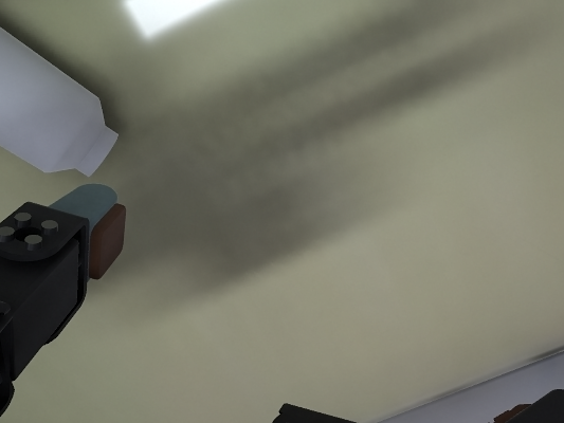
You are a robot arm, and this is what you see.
**Question:** Would the surface at (x=499, y=39) be farther from the viewpoint than the white cylinder at pixel (x=4, y=87)? Write 1 for yes and 0 for no.
**Answer:** 1

**Question:** From the camera's viewpoint, is the surface at (x=436, y=250) closer in than the surface at (x=550, y=6)? Write 1 for yes and 0 for no.
**Answer:** 0

**Question:** Does the surface at (x=461, y=179) lie farther from the camera than the surface at (x=193, y=378)? Write 1 for yes and 0 for no.
**Answer:** 0

**Question:** How far does the camera sit from the surface at (x=406, y=130), in centimetres?
**Answer:** 29.8

**Question:** From the camera, how far is the surface at (x=295, y=10), in centimetres?
**Answer:** 26.2

**Question:** How long would a straight line from the white cylinder at pixel (x=4, y=87) to the surface at (x=499, y=39) be, in centimetres?
**Answer:** 24.2

